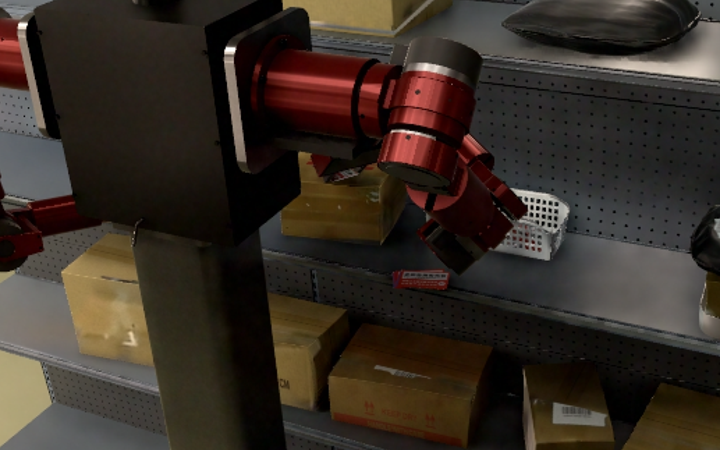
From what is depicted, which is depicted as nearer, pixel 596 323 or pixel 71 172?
pixel 71 172

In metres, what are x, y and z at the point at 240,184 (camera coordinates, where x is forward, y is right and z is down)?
(1.433, -0.164, -0.056)

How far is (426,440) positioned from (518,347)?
280 millimetres

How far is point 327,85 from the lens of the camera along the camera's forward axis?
131.7 centimetres

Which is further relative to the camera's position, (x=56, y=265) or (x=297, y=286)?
(x=56, y=265)

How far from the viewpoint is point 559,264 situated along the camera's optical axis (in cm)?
190.9

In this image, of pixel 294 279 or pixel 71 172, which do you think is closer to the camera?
pixel 71 172

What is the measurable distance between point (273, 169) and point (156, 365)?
401mm

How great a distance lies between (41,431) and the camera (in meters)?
3.035

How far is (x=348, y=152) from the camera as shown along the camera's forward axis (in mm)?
1343

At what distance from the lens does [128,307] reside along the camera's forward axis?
94.81 inches

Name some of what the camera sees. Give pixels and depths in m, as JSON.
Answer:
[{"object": "cardboard box", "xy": [398, 400], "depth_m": 2.149}, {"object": "tray", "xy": [713, 330], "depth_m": 1.658}]

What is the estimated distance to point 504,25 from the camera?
63.94 inches

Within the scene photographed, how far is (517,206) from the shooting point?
152.7 cm

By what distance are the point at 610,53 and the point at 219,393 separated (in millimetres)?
797

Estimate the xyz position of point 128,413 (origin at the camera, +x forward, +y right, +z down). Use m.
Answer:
(3.006, -0.658, 0.536)

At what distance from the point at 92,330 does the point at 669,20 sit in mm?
1561

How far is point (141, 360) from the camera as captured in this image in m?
2.477
